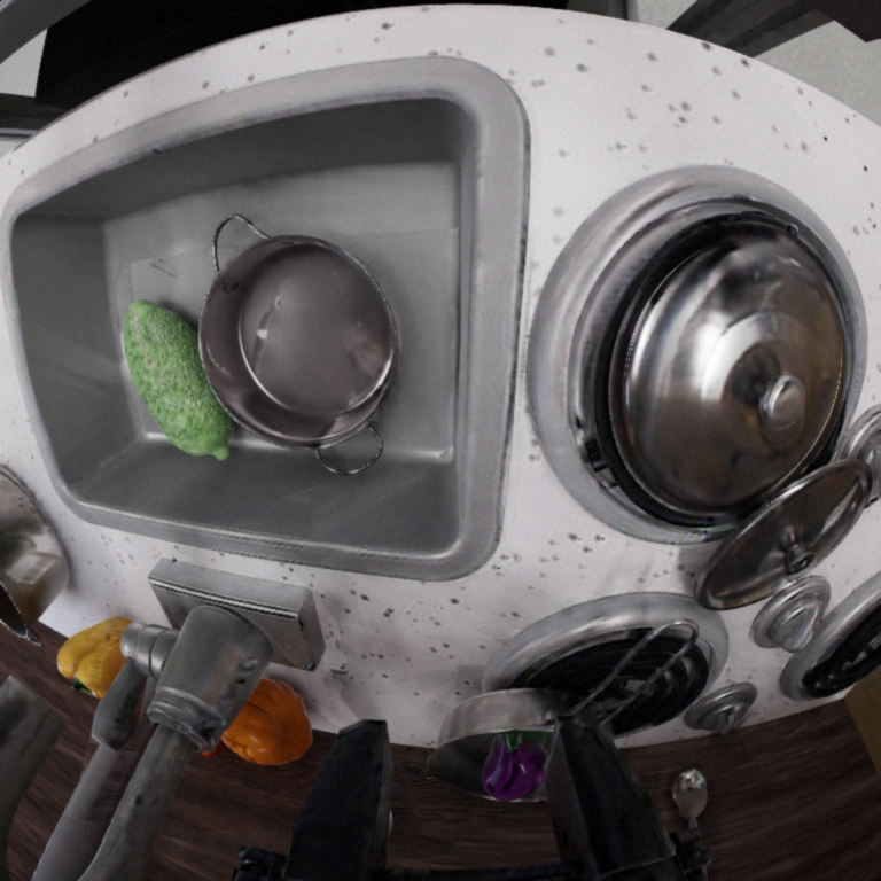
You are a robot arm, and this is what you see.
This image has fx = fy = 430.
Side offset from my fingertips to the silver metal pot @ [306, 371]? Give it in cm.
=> 7.3 to the left
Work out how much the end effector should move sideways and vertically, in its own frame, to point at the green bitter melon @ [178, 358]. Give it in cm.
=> 13.0 to the left, then 9.2 up
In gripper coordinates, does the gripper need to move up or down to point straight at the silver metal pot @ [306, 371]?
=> up
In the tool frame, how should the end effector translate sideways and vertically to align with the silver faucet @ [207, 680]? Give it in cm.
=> 10.3 to the left, then 3.2 down
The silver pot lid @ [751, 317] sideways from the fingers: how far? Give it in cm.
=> 7.1 to the right
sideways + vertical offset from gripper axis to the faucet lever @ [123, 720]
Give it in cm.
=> 15.2 to the left, then 5.6 down
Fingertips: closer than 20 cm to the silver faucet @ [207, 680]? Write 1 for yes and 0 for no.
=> 1
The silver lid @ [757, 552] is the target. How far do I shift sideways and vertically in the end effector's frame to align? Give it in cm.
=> 11.0 to the right, then 2.7 up
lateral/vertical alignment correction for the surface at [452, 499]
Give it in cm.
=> 0.2 to the left, then 2.7 up
